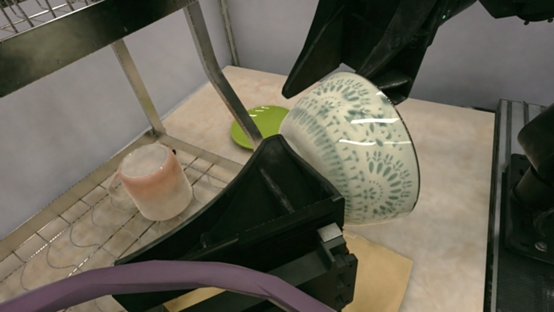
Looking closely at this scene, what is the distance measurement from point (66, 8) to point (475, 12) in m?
0.79

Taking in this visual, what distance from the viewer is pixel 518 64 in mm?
630

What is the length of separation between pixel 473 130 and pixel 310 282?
637 millimetres

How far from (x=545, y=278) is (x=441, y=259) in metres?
0.12

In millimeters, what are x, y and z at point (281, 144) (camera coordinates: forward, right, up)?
(193, 3, 7)

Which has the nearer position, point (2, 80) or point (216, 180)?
point (2, 80)

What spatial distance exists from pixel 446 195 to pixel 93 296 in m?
0.55

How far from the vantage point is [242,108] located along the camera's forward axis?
430 millimetres

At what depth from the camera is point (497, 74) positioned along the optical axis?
0.66 meters

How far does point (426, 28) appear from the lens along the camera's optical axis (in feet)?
0.71

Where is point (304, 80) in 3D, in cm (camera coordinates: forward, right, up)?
(27.3, 2.5, 6.8)

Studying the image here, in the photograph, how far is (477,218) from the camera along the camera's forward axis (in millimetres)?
474

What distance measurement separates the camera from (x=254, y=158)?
0.18 metres

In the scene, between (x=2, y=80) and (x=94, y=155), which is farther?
(x=94, y=155)

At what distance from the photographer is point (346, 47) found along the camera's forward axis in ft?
0.95

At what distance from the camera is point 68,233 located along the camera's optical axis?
539mm
